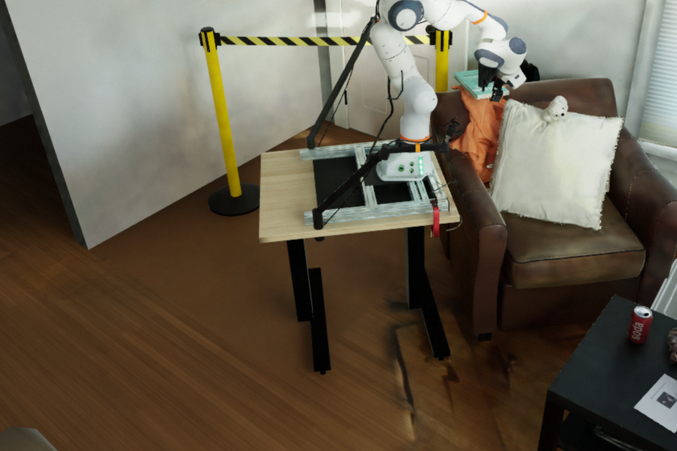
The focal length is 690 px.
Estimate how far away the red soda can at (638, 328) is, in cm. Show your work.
Actual span ≈ 12.9 cm
Opposite edges: (635, 342), (644, 306)
Span in the image = √((644 - 635)² + (342 - 306)²) = 37 px
Distance = focal length × actual span / span in the image = 690 × 12.9 / 37 = 240.6 cm
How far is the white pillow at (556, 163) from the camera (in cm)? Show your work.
Actual span ≈ 46.7 cm
Opposite edges: (496, 152), (610, 174)
Span in the image = √((610 - 496)² + (174 - 152)²) = 116 px
Distance = focal length × actual span / span in the image = 690 × 46.7 / 116 = 277.8 cm
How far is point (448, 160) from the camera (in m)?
3.019
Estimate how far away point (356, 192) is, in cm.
268.2
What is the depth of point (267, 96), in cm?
437.6
